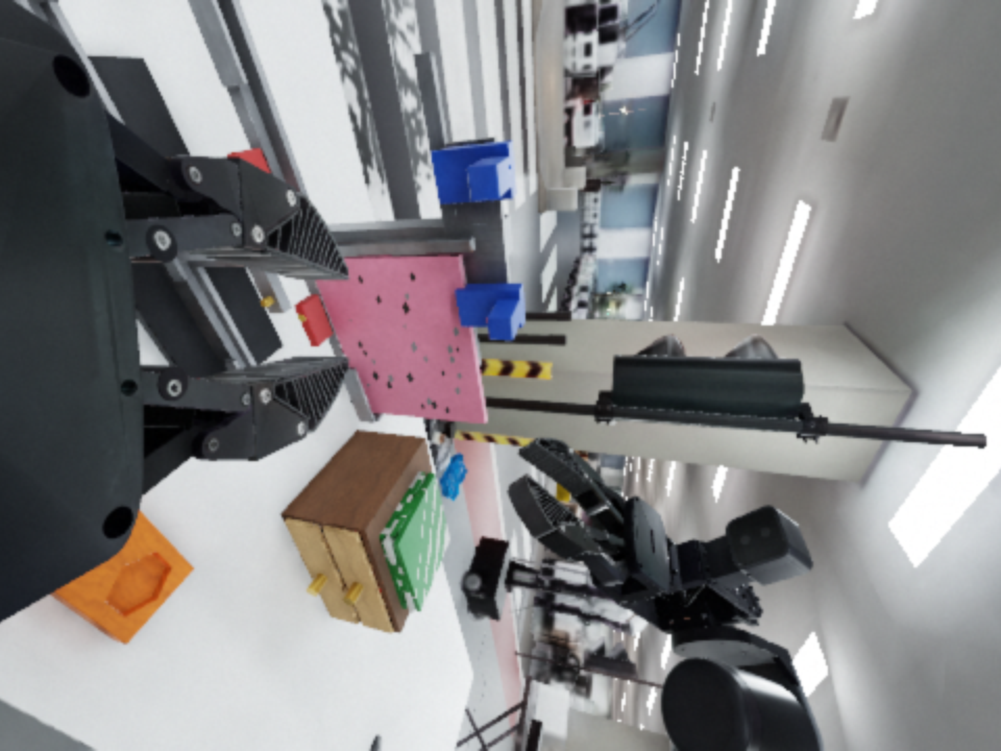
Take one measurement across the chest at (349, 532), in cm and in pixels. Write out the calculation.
Actual span ≈ 27.5 cm
Edge pixels: (335, 619), (366, 430)
Span in the image = sqrt((366 - 335)^2 + (619 - 430)^2) = 192 px
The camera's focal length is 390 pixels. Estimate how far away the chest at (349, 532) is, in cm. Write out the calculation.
Depth = focal length * actual span / span in the image = 390 * 27.5 / 192 = 55.9 cm
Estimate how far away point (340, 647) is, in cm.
63.3
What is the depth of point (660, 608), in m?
0.422
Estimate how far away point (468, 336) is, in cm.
29.6
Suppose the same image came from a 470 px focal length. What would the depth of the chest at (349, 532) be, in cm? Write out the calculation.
Depth = focal length * actual span / span in the image = 470 * 27.5 / 192 = 67.3 cm
